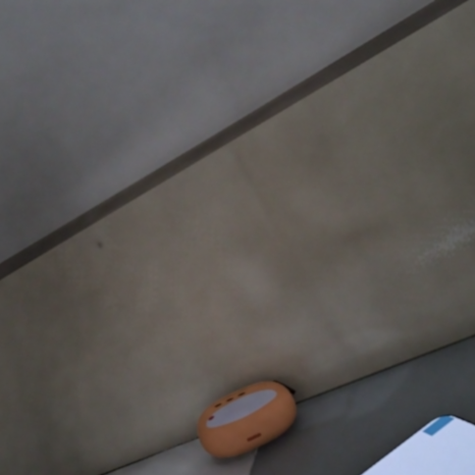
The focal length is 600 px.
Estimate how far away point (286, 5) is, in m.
0.361
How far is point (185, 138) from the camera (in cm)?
40.2
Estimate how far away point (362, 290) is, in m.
0.396
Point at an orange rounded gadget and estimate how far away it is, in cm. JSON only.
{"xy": [262, 412], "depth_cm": 38.8}
